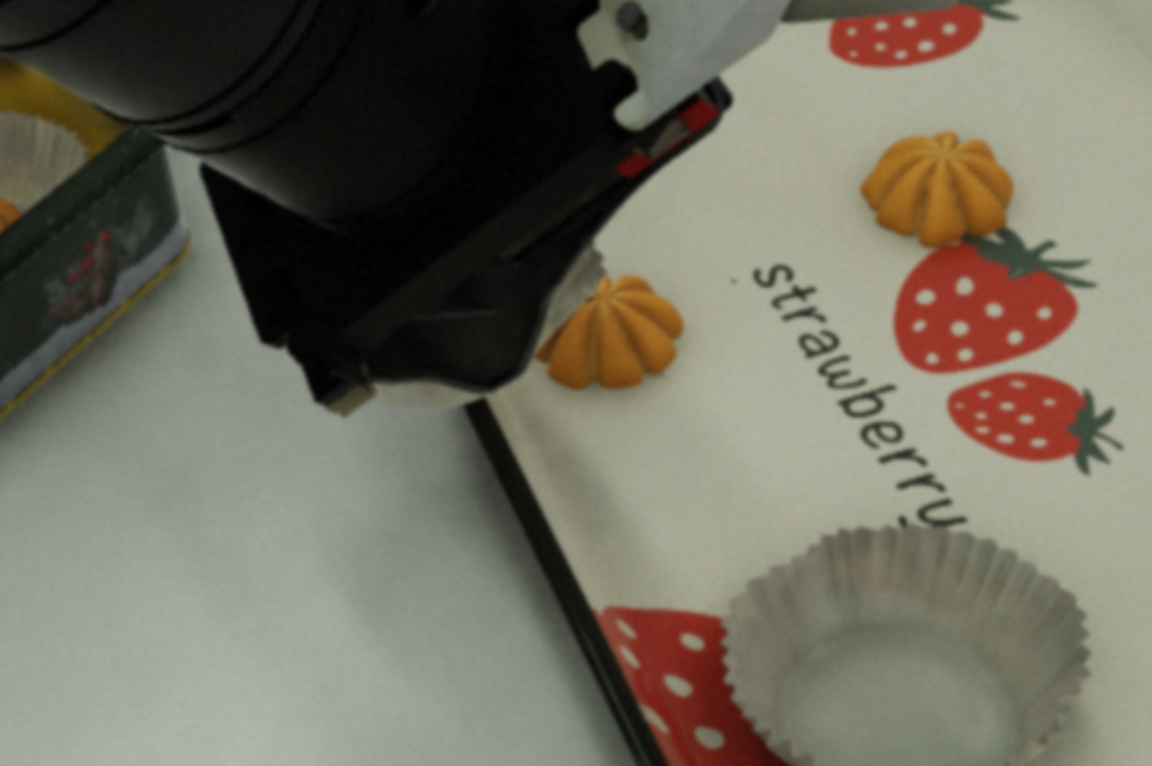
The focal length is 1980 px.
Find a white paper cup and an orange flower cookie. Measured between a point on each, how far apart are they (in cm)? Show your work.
White paper cup: at (961, 639), depth: about 48.1 cm
Orange flower cookie: at (927, 185), depth: about 58.4 cm
Gap across the image: about 12.7 cm
Depth gap = 58.4 - 48.1 = 10.3 cm
Straight-line distance = sqrt(gap across the image^2 + depth gap^2) = sqrt(12.7^2 + 10.3^2) = 16.4 cm
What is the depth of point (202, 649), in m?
0.514
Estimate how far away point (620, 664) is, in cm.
47.7
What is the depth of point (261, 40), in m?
0.316
